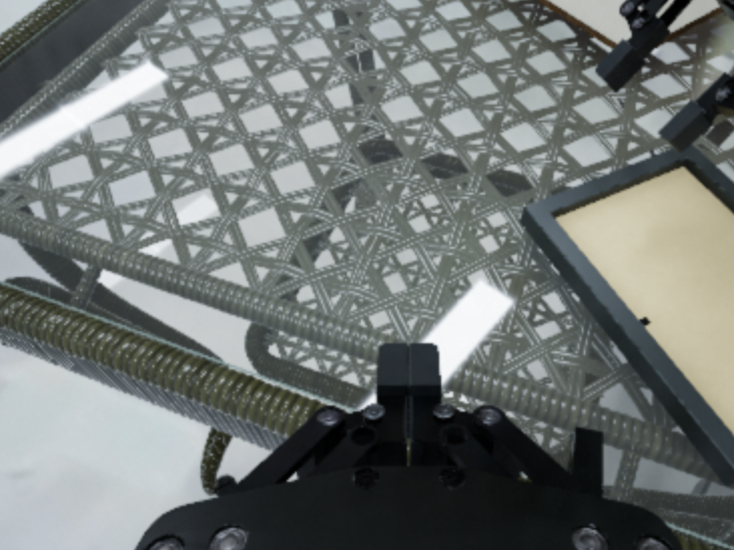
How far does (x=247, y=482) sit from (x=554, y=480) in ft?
0.196

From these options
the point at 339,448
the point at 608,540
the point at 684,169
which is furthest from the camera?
the point at 684,169

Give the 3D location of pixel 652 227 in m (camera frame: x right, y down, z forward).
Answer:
(0.150, -0.024, 0.275)

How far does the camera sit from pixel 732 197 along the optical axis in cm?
27.6

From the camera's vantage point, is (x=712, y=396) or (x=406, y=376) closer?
(x=406, y=376)

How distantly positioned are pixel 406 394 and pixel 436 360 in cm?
1.3

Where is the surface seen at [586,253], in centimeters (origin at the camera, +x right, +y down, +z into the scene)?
(11.1, -1.0, 26.8)

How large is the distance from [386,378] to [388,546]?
49mm

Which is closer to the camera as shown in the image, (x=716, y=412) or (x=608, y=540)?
(x=608, y=540)

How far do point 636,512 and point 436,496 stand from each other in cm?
3.5

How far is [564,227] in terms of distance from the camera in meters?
0.279

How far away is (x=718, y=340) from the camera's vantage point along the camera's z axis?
0.777ft

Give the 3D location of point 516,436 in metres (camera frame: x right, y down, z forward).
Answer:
(0.032, 0.035, 0.113)

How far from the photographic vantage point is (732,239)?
0.880 ft

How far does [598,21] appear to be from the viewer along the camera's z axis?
0.379m

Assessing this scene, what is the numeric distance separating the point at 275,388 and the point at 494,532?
0.539 ft

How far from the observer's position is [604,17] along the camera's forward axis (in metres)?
0.373

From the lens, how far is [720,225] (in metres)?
0.274

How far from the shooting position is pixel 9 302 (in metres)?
0.274

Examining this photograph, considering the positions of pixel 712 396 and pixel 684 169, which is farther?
pixel 684 169

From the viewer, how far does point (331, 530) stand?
9.1cm

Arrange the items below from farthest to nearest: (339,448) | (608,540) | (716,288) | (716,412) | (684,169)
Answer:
(684,169) > (716,288) > (716,412) > (339,448) > (608,540)

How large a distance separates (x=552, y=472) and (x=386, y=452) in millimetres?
36
